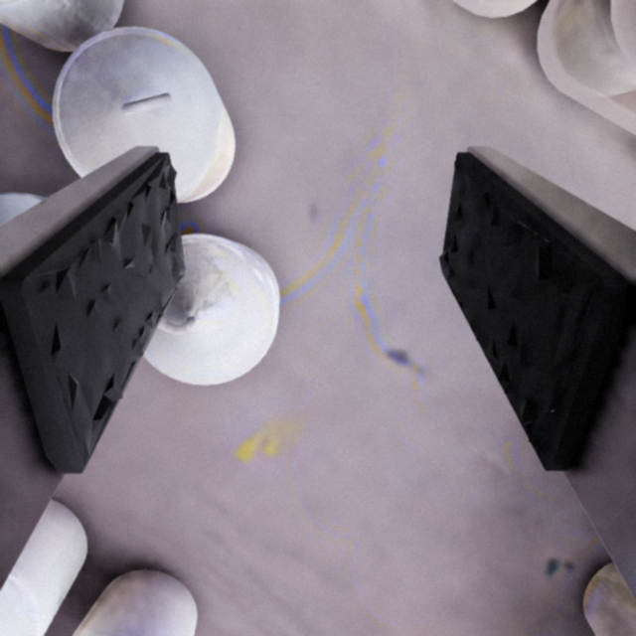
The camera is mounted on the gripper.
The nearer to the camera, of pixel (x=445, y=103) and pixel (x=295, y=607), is pixel (x=445, y=103).
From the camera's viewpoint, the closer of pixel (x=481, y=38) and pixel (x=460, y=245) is pixel (x=460, y=245).
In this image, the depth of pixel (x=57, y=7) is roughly 12.0 cm.
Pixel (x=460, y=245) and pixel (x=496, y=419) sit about 10.4 cm from each other.
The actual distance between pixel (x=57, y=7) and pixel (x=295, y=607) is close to 19.2 cm.
